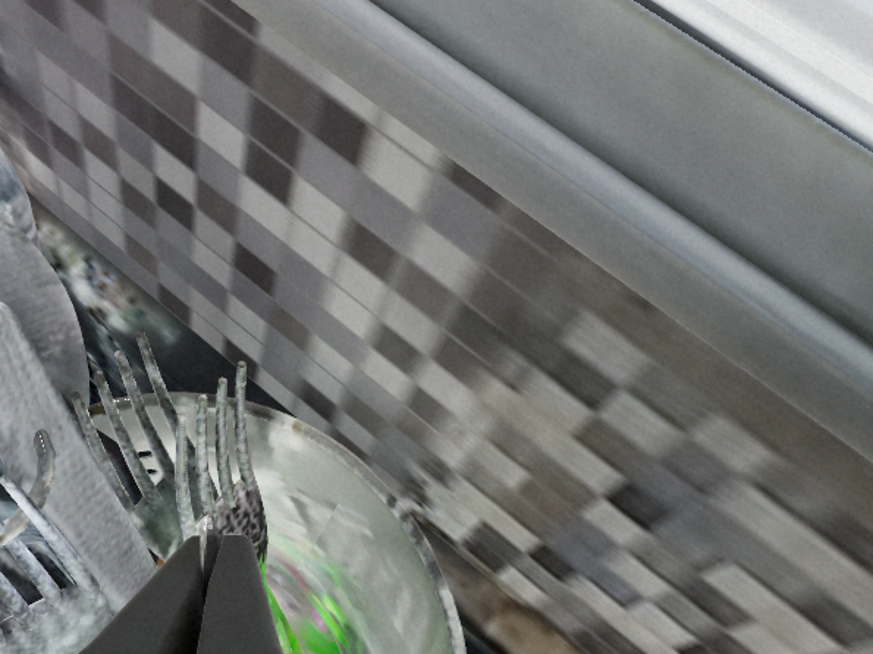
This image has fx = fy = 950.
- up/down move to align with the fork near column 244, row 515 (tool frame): 5 cm down
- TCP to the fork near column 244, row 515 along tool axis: 8 cm
